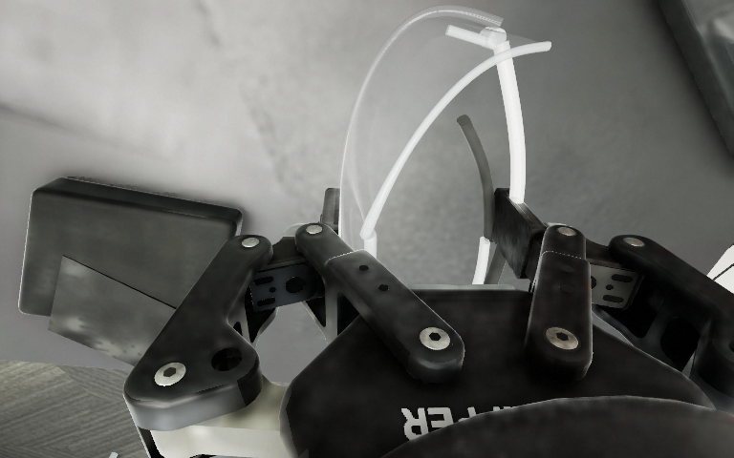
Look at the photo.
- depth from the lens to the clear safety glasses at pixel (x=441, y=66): 108 millimeters
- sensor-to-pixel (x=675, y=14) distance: 204 millimeters
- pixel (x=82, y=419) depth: 1570 millimeters
